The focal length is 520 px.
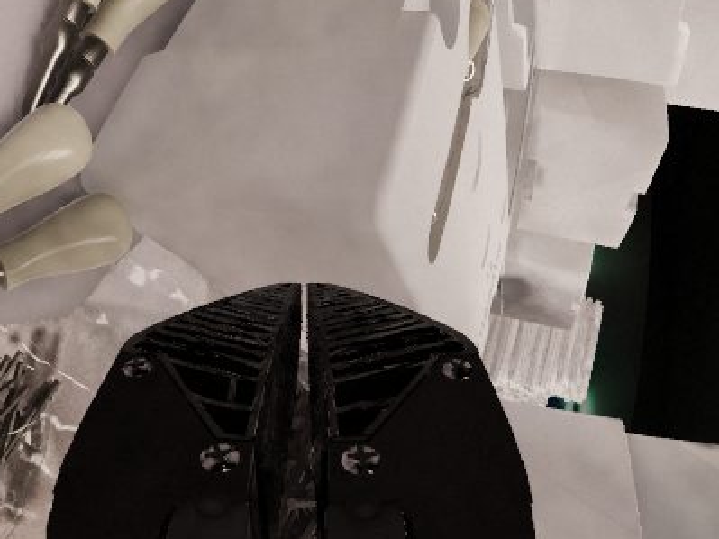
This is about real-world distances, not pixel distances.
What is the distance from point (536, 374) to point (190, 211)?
1354 mm

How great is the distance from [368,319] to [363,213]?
0.107 feet

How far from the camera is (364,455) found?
5.8 cm

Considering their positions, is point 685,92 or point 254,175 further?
point 685,92

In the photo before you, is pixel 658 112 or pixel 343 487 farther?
pixel 658 112

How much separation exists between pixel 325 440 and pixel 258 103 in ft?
0.345

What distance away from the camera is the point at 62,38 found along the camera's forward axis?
12.2 cm

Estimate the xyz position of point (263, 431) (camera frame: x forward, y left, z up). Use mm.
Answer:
(63, 12, -21)

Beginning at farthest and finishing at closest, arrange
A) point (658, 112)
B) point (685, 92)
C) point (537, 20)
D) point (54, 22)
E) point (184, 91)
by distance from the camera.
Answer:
point (685, 92)
point (658, 112)
point (537, 20)
point (184, 91)
point (54, 22)

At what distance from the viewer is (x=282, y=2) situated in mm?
155

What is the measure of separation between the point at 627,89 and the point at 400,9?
28.9 cm

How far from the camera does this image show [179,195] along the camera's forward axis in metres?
0.138

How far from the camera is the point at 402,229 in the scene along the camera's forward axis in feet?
0.439

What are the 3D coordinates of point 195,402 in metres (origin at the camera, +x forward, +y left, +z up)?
(0.067, 0.022, -0.018)

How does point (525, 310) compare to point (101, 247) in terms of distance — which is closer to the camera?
point (101, 247)

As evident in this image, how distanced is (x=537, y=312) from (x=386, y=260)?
530mm

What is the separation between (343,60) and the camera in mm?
136

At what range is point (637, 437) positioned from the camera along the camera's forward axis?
350 mm

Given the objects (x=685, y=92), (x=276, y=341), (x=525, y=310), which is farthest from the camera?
(x=525, y=310)

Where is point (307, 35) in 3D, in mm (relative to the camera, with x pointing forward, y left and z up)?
(145, 15, 71)

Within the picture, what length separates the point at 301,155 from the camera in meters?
0.126

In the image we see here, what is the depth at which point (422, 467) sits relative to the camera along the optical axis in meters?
0.057

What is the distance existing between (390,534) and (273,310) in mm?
57
